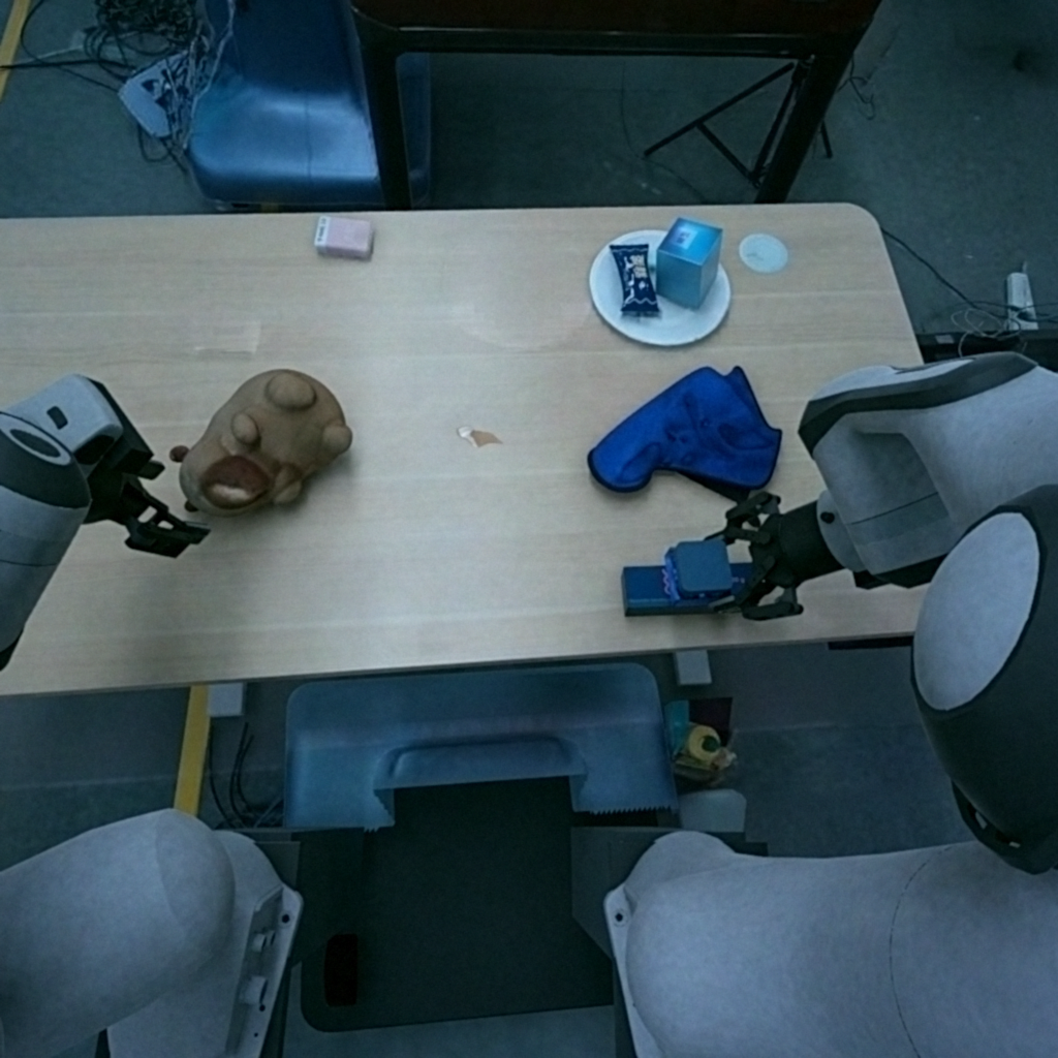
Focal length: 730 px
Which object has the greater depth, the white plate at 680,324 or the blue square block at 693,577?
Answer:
The white plate
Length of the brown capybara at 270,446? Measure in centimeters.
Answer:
23.0 centimetres
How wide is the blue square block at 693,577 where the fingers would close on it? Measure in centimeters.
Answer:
7.2 centimetres
